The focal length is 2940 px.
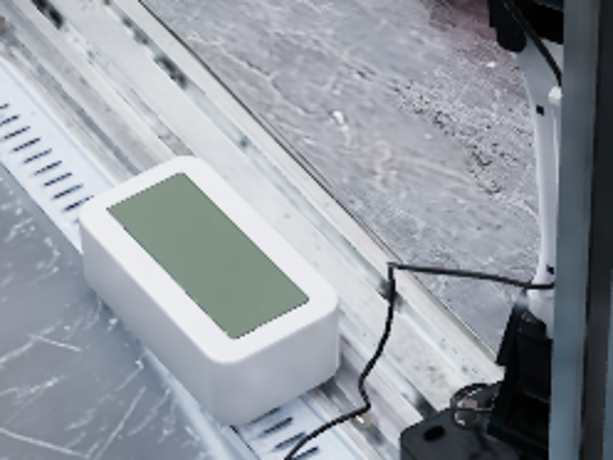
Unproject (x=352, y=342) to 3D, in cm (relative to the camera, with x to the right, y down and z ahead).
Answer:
(2.2, 5.5, 144.6)

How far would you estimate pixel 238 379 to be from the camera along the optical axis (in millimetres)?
1376

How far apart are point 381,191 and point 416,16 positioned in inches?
5.52

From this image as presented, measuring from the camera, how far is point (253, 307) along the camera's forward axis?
139.0cm

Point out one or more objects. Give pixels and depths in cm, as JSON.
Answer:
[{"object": "white digital timer", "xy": [189, 243], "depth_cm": 142.1}]

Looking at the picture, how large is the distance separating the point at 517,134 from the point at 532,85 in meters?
0.448

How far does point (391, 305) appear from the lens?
4.304ft

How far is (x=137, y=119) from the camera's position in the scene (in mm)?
1563

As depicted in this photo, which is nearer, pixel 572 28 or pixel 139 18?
pixel 572 28

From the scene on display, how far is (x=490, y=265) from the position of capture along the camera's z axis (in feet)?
4.859

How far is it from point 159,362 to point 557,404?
762 millimetres

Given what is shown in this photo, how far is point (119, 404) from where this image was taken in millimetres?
1413

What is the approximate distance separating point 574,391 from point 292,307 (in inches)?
28.38

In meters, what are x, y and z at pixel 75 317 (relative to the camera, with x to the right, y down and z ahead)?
(-0.114, 0.043, 1.455)

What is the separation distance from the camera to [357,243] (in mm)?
1494

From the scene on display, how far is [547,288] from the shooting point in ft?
3.927
